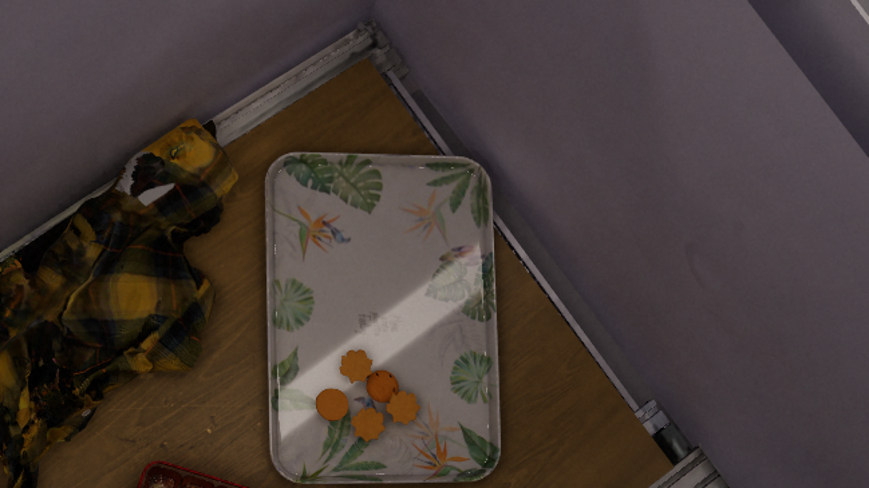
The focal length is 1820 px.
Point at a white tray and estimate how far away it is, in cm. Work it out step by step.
Position in the image: (391, 249)
Edge pixels: (379, 153), (385, 483)
Apparent size = √((385 − 379)² + (483 − 153)²) = 330 px
Actual size ≈ 44.8 cm
Depth = focal length × actual size / apparent size = 1820 × 44.8 / 330 = 247.1 cm
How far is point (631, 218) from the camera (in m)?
2.187
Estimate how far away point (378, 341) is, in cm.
242.3
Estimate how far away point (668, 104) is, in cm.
188.6
